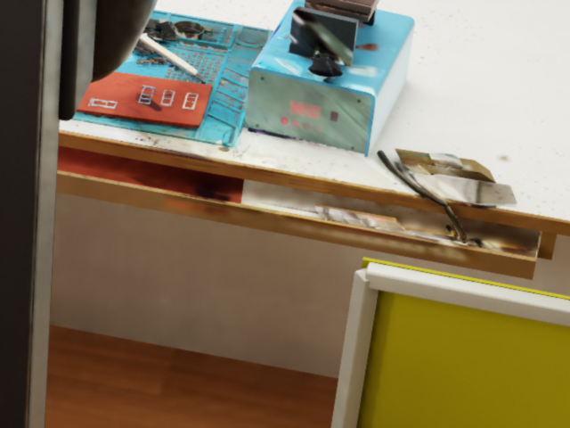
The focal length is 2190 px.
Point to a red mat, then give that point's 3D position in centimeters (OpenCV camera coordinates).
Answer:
(126, 97), at (-19.9, -14.5, 273.6)

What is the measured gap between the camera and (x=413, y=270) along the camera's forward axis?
7.453 ft

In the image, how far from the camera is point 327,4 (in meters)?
2.689

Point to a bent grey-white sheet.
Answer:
(468, 193)

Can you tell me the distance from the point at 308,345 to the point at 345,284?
139 millimetres

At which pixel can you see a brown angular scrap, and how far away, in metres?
(429, 166), 2.667 metres

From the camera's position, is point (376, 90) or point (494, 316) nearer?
point (494, 316)

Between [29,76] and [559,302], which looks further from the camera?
[559,302]

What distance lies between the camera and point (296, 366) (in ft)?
11.749

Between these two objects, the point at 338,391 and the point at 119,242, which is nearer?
the point at 338,391

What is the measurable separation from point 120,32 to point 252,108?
48.2 cm

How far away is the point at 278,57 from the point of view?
2.687 m

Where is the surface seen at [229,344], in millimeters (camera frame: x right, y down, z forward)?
(-91, 213, 3581)

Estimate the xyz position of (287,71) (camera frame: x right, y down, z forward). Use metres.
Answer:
(0.003, -0.173, 2.660)

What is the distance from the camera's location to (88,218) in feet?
11.464

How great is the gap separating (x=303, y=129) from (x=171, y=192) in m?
0.184

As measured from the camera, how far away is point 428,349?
2329 millimetres

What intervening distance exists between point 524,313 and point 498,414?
15.8 centimetres

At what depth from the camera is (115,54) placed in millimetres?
2258

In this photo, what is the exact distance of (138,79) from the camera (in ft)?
9.104

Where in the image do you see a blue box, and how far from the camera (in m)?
(305, 70), 2.666 m
